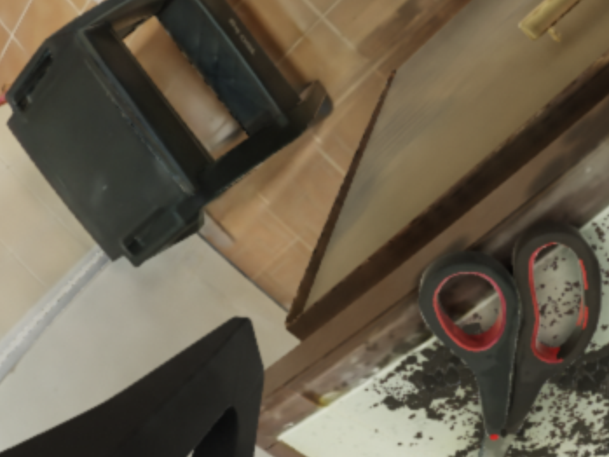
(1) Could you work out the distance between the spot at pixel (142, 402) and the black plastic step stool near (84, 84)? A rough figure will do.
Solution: Best guess: 33 inches.
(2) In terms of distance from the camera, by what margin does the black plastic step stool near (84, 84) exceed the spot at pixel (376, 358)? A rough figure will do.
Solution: by 22 inches
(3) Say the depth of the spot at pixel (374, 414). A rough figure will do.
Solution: Roughly 10 inches from the viewpoint.
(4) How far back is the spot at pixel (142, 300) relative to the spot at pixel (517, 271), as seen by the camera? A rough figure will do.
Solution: Estimated 36 inches.
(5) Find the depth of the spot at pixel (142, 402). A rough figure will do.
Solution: Depth: 2 inches.
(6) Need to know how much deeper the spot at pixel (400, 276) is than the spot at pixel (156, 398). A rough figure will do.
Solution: Just about 7 inches.
